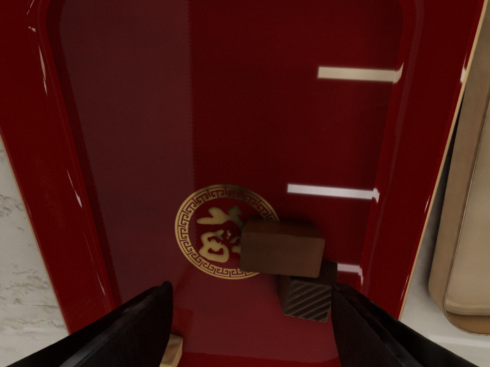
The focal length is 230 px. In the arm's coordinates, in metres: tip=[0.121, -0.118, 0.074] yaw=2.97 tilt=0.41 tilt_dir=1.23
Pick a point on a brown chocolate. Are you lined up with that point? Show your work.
Brown chocolate: at (283, 237)
Spot straight below the gripper: (261, 252)
Error right in the picture ≈ 0.011 m
Error up in the picture ≈ 0.019 m
Picture right, in the arm's axes = (cos(yaw), sin(yaw)) = (cos(2.97), sin(2.97)) = (-0.985, 0.171)
Picture up, in the arm's axes = (-sin(yaw), cos(yaw)) = (-0.171, -0.985)
Move = error right * picture right + error up * picture up = 0.011 * (-0.985, 0.171) + 0.019 * (-0.171, -0.985) = (-0.014, -0.017) m
New position = tip + move = (0.121, -0.118) + (-0.014, -0.017) = (0.107, -0.135) m
Length of the move = sqrt((-0.014)^2 + (-0.017)^2) = 0.022 m
Lined up (within 0.02 m)? 0.022 >= 0.02, so no
